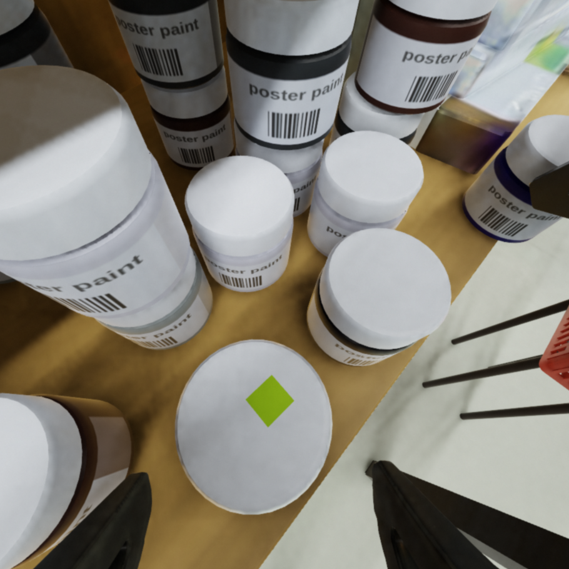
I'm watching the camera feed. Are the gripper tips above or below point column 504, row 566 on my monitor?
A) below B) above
B) above
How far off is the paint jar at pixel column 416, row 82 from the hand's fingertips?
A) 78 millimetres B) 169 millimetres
B) 169 millimetres
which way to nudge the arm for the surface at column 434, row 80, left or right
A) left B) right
B) right
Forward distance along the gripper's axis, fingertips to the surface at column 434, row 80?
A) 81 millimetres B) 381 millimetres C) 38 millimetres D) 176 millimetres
A) 81 millimetres
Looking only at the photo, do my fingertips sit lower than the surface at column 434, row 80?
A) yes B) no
A) yes
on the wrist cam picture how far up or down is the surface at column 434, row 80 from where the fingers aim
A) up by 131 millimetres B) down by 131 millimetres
A) up by 131 millimetres
